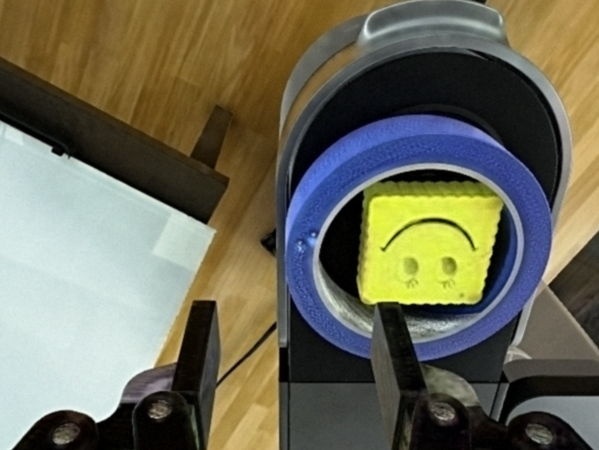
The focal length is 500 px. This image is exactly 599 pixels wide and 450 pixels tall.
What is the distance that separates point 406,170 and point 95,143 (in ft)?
0.706

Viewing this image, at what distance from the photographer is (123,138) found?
31.0 centimetres

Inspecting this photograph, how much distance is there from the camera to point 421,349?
8.47 inches

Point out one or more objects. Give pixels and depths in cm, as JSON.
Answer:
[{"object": "black stand", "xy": [90, 133], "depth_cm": 30.8}, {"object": "blue tape roll", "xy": [321, 302], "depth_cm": 20.3}]

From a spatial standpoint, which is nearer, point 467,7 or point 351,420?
point 467,7

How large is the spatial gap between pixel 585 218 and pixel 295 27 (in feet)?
1.241

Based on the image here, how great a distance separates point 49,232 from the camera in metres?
0.286

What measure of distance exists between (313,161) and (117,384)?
0.580ft

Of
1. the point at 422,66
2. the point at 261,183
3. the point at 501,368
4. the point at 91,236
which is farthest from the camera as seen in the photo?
the point at 261,183

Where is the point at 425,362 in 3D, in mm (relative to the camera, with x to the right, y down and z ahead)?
(64, 70, 250)

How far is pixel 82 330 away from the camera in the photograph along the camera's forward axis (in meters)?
0.278

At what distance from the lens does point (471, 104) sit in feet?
0.631

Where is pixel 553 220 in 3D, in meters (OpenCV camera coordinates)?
(0.108, -0.001, 0.216)

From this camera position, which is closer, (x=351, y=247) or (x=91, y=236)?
(x=351, y=247)

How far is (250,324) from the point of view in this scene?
62.3 cm

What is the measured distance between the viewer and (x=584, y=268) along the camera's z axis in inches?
57.86

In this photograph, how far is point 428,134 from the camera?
17.2 cm

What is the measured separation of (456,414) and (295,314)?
0.134 metres
